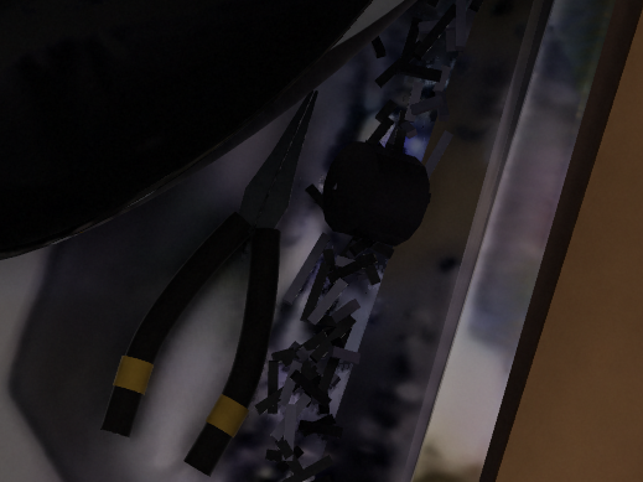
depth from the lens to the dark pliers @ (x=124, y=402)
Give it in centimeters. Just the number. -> 38.4
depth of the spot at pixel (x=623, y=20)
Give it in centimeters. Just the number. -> 42.4
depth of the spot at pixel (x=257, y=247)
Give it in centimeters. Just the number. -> 39.6
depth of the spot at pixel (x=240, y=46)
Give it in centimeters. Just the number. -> 40.3
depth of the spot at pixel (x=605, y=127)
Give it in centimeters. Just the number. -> 41.2
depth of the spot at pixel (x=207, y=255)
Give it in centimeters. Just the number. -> 39.4
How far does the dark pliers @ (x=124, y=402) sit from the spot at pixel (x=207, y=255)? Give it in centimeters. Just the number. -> 4.9
